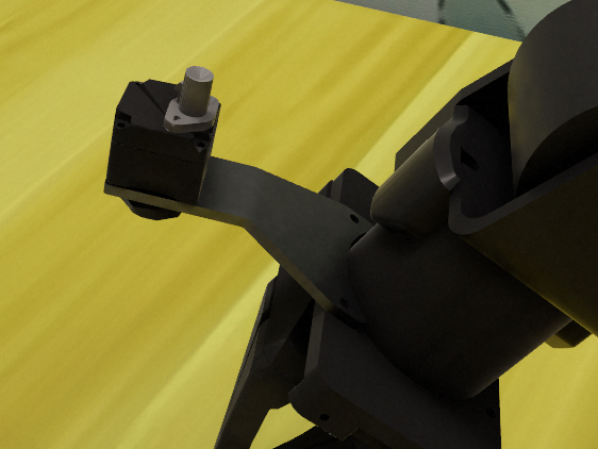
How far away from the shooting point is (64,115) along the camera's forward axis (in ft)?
2.27

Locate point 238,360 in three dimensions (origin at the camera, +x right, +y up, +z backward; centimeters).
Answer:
(-2.6, -5.9, -52.1)

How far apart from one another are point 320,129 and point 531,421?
0.24 meters

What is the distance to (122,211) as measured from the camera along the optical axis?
614mm

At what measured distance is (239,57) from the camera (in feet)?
2.43

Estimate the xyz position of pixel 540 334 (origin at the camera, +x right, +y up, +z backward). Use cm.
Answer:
(6.5, -3.0, -32.3)

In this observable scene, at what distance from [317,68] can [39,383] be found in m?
0.29

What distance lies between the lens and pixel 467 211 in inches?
11.86

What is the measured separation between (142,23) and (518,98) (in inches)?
19.66

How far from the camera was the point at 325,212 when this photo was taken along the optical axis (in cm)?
35.2

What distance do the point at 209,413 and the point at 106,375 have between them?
0.168 ft

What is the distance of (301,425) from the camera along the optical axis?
489 mm

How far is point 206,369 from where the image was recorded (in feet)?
1.70

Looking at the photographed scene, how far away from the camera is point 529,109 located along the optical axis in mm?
301

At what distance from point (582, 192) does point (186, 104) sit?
10.3 centimetres

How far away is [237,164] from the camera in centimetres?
34.3

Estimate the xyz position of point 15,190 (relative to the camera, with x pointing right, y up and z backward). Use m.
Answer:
(-0.147, 0.017, -0.630)
